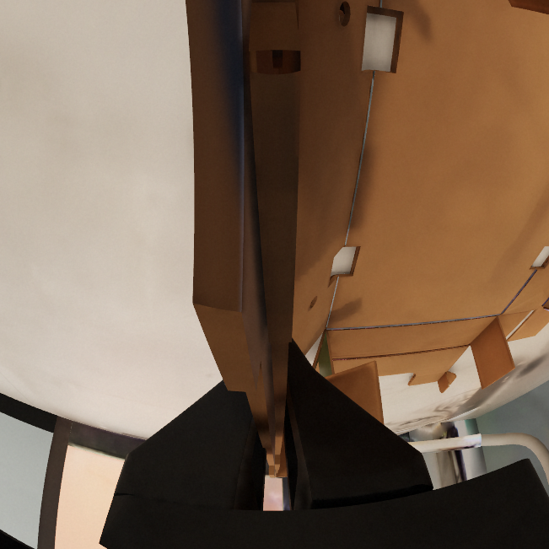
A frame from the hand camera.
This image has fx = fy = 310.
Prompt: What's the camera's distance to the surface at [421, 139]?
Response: Estimated at 16.7 cm.

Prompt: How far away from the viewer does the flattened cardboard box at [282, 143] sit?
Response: Depth: 1.8 cm.

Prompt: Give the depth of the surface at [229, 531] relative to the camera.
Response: Roughly 3.1 cm.

